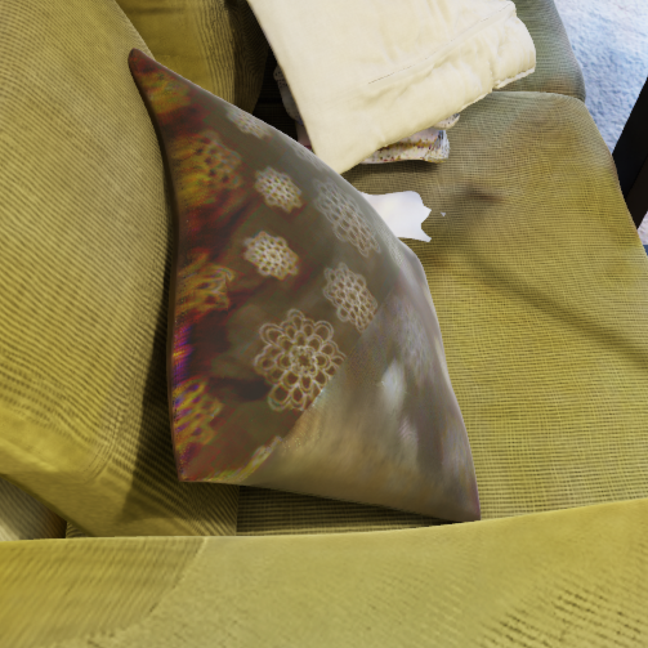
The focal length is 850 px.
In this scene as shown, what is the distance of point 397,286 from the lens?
0.89 m

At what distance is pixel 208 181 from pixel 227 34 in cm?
37.7

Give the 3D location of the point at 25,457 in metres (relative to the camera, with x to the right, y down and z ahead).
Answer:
(-0.225, 0.101, 0.648)

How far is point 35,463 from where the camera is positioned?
65.7 centimetres

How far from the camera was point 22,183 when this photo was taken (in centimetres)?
65.2

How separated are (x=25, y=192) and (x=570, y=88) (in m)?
1.05

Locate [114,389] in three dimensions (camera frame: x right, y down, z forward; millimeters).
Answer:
(-171, 53, 698)

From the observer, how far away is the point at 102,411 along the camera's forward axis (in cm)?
68.3

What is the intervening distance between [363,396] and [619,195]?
2.281 feet

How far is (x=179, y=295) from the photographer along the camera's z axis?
2.369 ft

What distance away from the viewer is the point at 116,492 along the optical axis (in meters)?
0.71

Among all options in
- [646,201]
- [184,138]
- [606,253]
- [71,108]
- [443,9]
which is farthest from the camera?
[646,201]

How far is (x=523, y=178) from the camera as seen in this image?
1.27 meters

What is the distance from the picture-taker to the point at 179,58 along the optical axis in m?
1.04

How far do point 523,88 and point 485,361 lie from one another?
575mm

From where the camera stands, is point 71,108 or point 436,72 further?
point 436,72

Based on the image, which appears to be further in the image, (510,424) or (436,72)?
(436,72)
